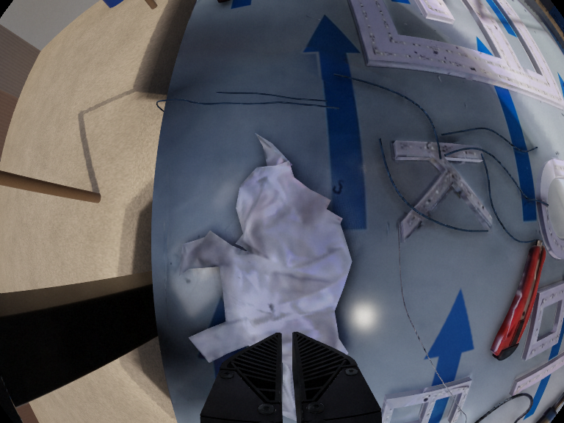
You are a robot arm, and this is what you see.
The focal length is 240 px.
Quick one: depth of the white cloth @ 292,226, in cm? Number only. 18.6
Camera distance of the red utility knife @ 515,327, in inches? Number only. 5.8
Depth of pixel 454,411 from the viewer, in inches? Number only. 5.9
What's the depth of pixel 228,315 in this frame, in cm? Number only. 20.7
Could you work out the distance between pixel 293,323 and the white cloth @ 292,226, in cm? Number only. 8.0
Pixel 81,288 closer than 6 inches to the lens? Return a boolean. False
